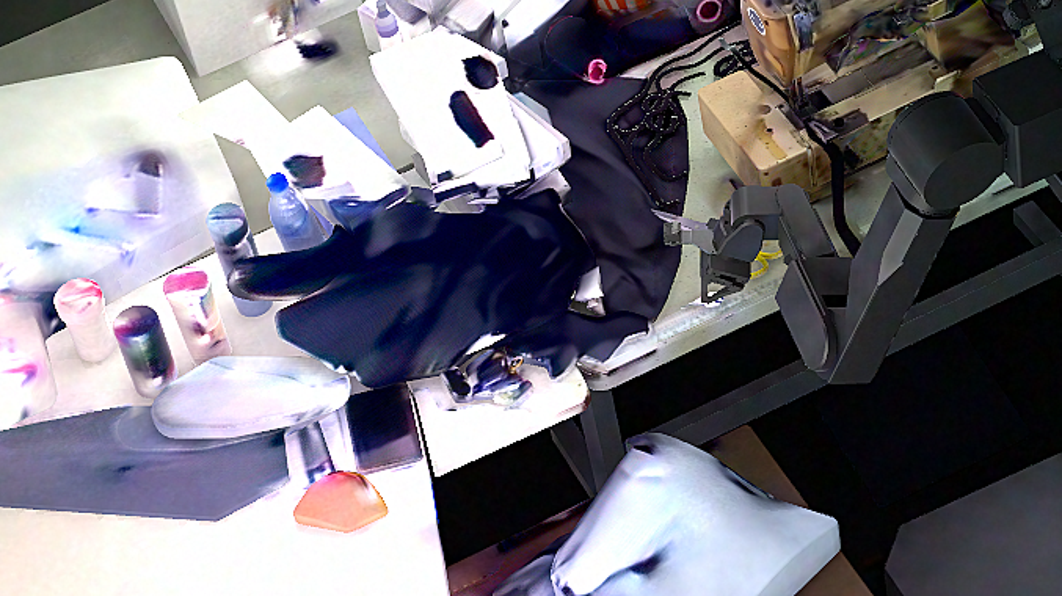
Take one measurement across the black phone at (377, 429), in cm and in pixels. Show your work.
Actual size: about 9.9 cm
Edges: (349, 436), (415, 421)
Size in the image = sqrt((415 - 349)^2 + (436 - 421)^2) = 68 px
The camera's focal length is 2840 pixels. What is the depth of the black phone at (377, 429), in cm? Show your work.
Distance from the camera = focal length * actual size / size in the image = 2840 * 9.9 / 68 = 413.5 cm
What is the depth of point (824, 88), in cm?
438.8
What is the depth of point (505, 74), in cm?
464.4
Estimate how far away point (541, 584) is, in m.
4.208
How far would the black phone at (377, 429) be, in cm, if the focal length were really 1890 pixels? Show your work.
Distance from the camera = focal length * actual size / size in the image = 1890 * 9.9 / 68 = 275.2 cm
